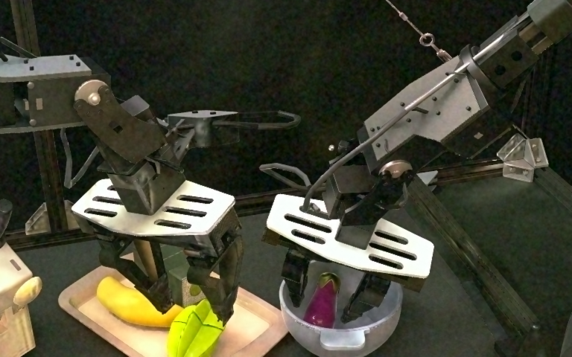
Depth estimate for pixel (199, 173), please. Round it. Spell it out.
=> One hundred six centimetres.
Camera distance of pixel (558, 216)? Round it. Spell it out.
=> One hundred seven centimetres.
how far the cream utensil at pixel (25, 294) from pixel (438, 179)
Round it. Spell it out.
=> Fifty-six centimetres.
